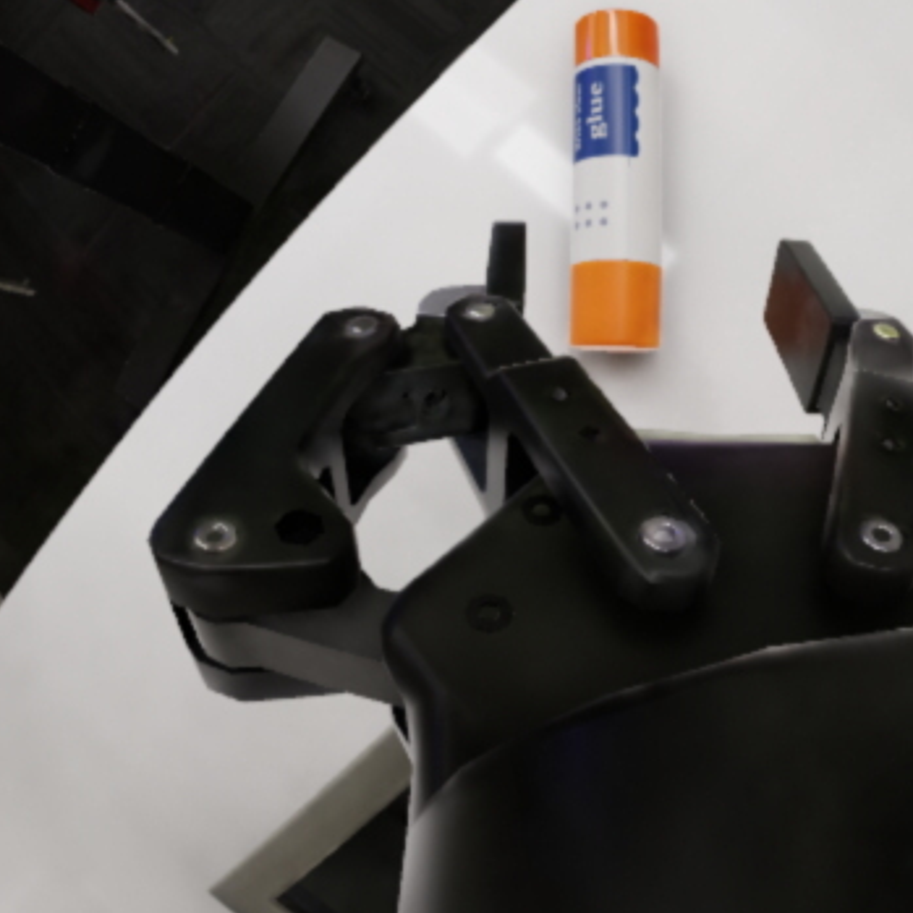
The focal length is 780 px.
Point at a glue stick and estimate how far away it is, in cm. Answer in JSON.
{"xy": [616, 210], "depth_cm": 21.6}
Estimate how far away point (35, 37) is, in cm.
117.2
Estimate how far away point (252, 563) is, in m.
0.078
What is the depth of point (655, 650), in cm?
7.3
